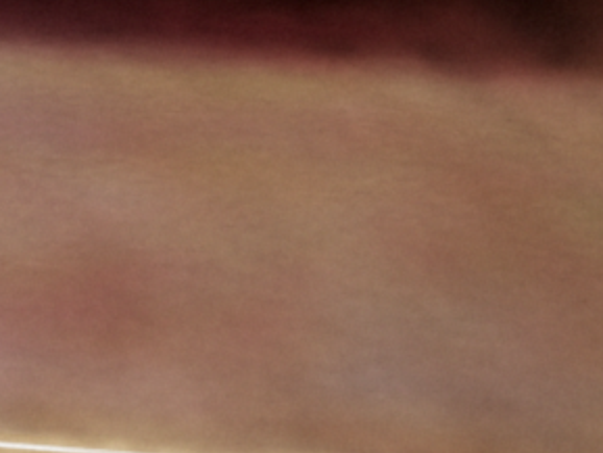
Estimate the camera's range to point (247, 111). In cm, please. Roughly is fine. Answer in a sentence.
The range from the camera to point (247, 111) is 8 centimetres.
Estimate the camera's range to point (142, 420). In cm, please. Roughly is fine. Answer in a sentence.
The range from the camera to point (142, 420) is 6 centimetres.
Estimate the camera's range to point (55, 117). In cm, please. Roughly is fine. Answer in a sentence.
The range from the camera to point (55, 117) is 8 centimetres.
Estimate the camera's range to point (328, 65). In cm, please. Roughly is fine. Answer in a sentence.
The range from the camera to point (328, 65) is 8 centimetres.
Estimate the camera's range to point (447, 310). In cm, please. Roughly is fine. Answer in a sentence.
The range from the camera to point (447, 310) is 6 centimetres.
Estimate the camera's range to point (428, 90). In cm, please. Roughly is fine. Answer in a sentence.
The range from the camera to point (428, 90) is 8 centimetres.
